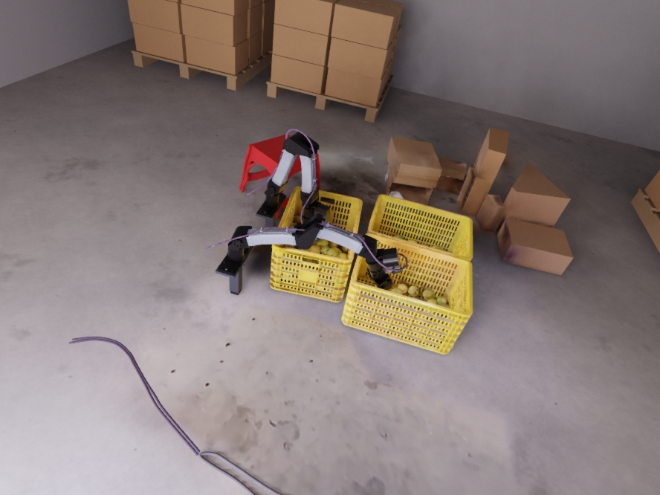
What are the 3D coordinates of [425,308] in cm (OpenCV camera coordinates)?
(37.1, 23.6, 161.6)

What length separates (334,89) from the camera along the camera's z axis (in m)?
3.42

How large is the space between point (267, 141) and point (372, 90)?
140.2cm

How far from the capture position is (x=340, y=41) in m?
3.19

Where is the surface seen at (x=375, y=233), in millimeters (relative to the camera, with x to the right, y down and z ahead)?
(207, -62, 1892)

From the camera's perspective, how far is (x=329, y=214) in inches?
76.01

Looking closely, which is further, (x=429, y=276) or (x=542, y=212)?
(x=542, y=212)

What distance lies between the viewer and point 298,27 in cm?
319.9

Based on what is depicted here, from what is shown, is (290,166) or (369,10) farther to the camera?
(369,10)

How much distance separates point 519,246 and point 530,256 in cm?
9.2

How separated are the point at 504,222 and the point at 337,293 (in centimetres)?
119.1

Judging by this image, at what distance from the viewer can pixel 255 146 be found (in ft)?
7.44

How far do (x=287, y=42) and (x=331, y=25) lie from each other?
366mm

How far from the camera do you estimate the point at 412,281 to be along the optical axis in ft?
6.59

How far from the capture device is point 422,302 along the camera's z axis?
1.60 m

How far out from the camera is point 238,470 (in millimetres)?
1289

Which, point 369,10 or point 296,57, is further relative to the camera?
point 296,57
